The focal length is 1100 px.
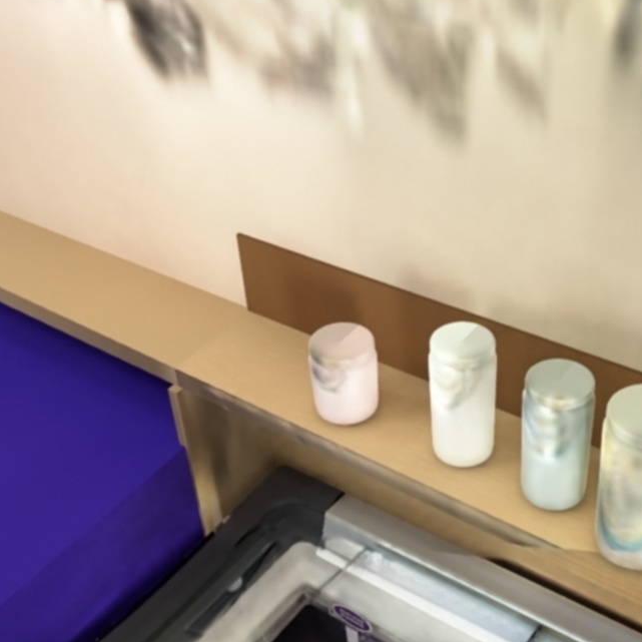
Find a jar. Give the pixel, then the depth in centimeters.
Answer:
(332,348), 132.8 centimeters

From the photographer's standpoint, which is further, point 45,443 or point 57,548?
point 45,443

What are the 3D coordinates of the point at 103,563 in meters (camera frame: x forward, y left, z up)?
(1.493, 0.294, -0.328)

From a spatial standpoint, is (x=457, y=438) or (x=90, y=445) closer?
(x=457, y=438)

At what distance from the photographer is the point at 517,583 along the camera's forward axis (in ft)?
4.928

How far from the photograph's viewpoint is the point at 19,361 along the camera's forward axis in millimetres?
1757

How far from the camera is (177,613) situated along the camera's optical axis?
1.539 meters

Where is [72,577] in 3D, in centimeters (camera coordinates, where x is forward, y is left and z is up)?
(144.9, 32.6, -33.7)

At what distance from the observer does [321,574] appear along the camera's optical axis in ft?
5.520

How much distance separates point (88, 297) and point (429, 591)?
25.81 inches

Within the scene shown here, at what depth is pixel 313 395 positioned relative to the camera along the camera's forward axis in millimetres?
1378

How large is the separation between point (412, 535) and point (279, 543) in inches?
8.22

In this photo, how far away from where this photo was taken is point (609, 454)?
1082 millimetres

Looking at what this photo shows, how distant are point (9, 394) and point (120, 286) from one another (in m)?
0.241

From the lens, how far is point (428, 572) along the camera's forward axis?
1.547 metres

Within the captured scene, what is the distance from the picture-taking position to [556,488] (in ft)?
3.933

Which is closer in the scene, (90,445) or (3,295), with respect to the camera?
(90,445)

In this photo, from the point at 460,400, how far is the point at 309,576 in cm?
59.1
